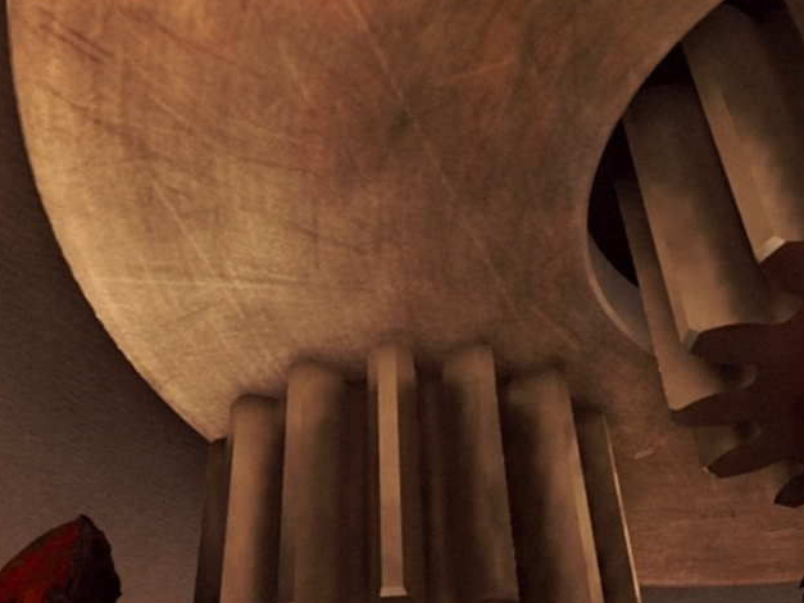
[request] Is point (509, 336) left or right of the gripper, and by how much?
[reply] 3 mm to the right
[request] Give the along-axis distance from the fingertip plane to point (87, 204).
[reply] approx. 8 mm
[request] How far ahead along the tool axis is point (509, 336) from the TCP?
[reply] approx. 11 mm
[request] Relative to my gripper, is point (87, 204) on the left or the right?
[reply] left
